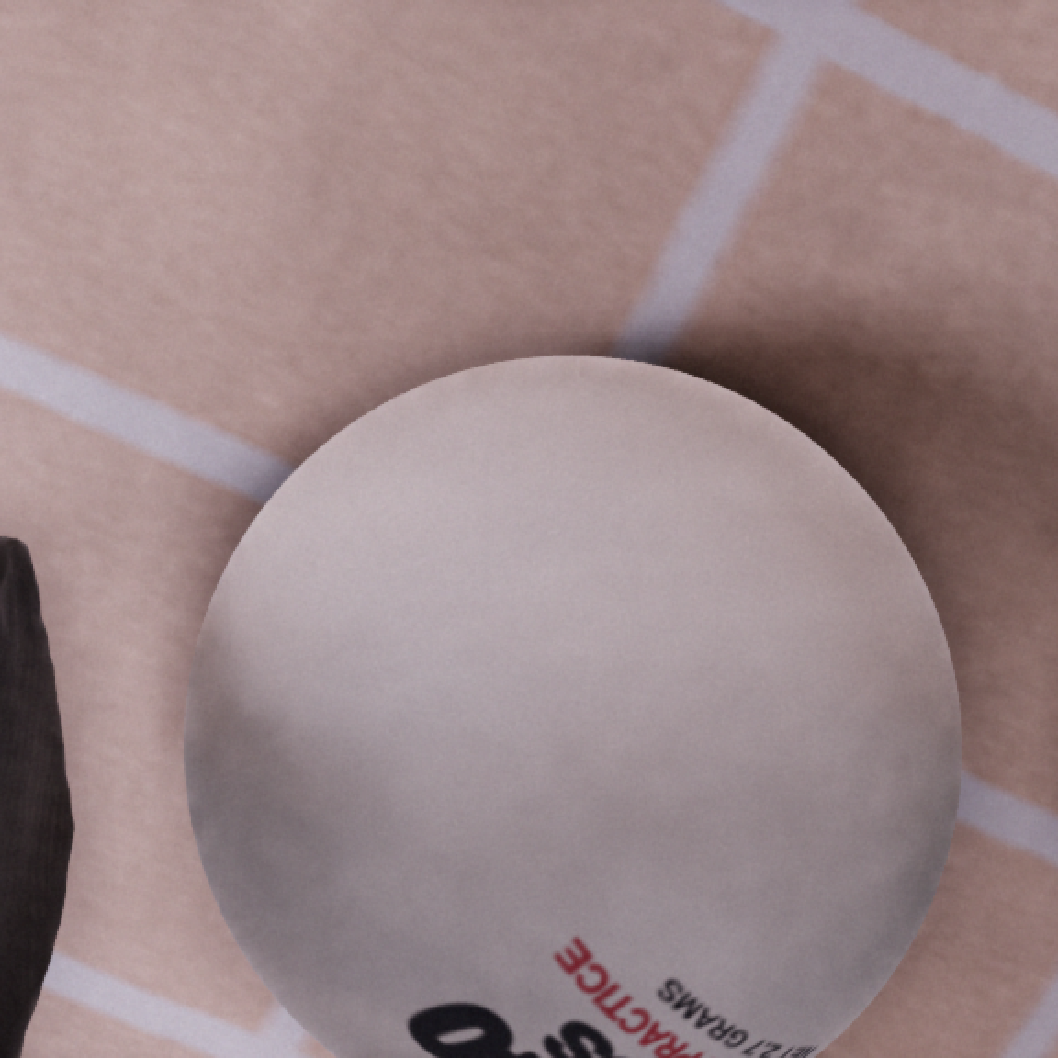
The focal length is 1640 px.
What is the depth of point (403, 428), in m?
0.078
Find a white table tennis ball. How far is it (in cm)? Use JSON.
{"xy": [524, 689], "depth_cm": 6.8}
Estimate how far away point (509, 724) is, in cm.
6.7
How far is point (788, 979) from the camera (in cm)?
7.1
